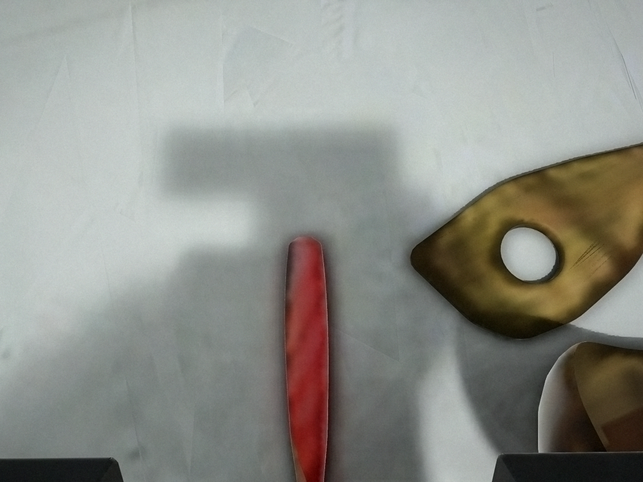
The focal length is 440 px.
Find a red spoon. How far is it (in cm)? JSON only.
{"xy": [309, 276], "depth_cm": 16.7}
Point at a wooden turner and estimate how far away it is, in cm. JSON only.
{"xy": [475, 274], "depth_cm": 16.9}
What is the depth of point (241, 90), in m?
0.205
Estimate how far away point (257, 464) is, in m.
0.153
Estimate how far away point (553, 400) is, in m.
0.111
